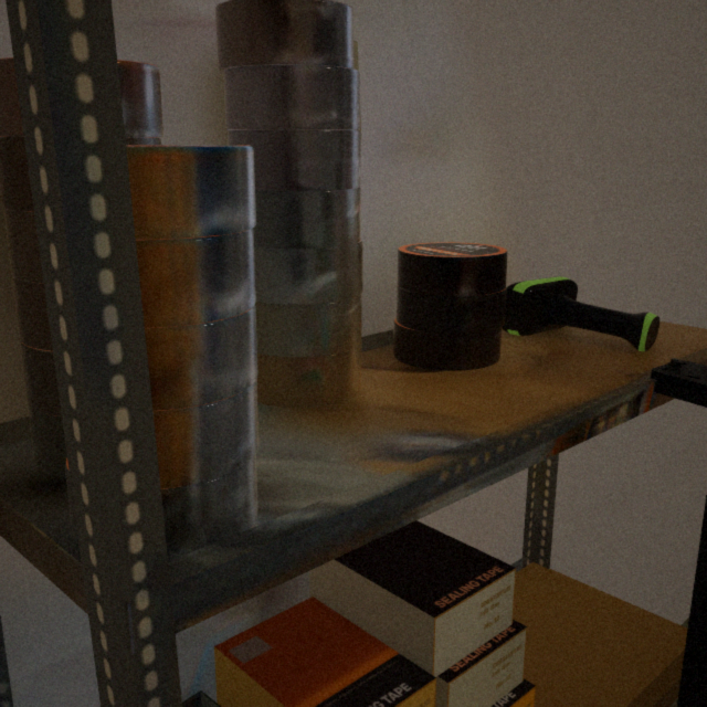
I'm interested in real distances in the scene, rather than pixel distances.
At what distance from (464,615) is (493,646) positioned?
74mm

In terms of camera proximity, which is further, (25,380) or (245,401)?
(25,380)

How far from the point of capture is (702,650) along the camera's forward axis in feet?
2.865

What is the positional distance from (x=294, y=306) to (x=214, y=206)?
0.293 m

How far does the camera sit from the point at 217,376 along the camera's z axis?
0.470 m

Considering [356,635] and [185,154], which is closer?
[185,154]

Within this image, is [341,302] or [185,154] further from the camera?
[341,302]

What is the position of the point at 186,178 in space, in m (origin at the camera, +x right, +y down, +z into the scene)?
(-0.095, -0.099, 0.432)

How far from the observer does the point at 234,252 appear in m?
0.466

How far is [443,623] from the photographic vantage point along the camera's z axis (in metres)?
0.852

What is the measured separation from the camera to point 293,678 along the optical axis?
84.9 centimetres

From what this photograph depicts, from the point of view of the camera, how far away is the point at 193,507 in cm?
48.1

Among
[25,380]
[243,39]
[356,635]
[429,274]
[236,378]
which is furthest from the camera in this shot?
[356,635]

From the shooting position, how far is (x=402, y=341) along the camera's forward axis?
0.918 meters

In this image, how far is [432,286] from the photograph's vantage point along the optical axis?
34.20 inches

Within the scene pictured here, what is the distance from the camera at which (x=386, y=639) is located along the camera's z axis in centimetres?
90.7

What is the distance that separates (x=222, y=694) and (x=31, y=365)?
517 millimetres

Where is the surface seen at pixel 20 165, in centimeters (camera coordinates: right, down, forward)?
(-23.7, -13.4, 54.3)

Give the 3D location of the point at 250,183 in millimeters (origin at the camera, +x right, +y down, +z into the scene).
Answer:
(-65, -106, 477)

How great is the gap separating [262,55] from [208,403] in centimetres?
34.3

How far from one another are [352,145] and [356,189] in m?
0.044

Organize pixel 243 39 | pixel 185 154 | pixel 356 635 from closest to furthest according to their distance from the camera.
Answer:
pixel 185 154 → pixel 243 39 → pixel 356 635

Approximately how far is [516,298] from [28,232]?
0.661 metres
